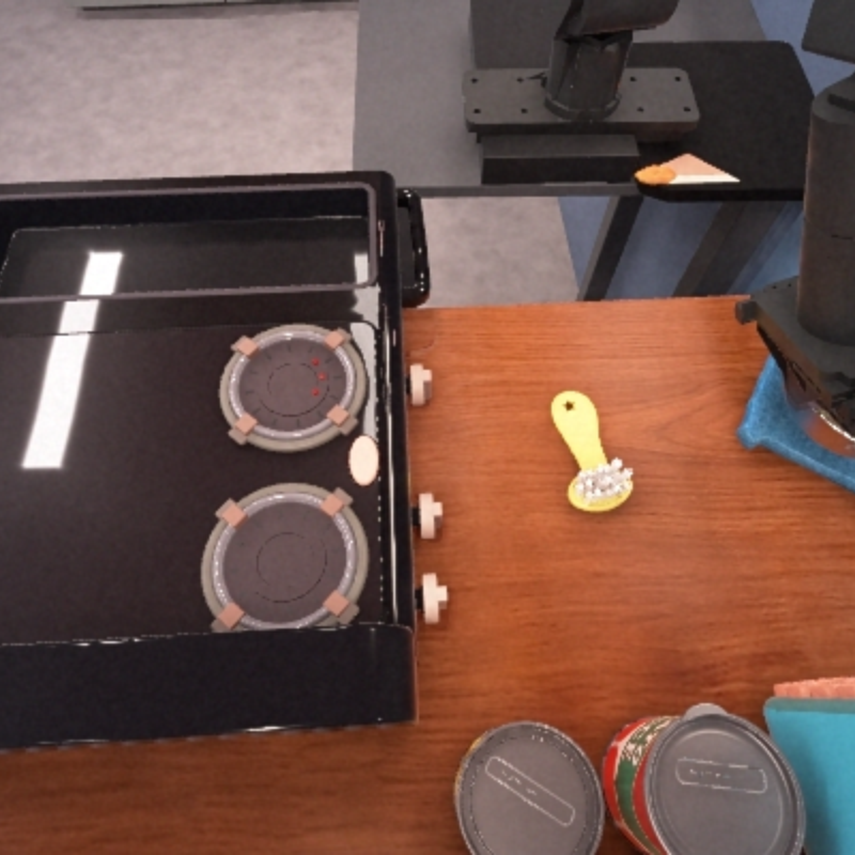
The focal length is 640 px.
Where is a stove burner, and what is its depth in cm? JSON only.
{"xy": [289, 535], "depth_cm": 34.5}
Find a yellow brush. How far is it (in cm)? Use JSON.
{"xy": [595, 494], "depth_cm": 39.0}
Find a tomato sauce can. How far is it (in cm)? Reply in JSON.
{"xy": [638, 804], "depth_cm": 28.5}
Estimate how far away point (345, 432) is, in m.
0.370
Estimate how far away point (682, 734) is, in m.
0.287
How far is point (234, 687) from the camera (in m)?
0.278
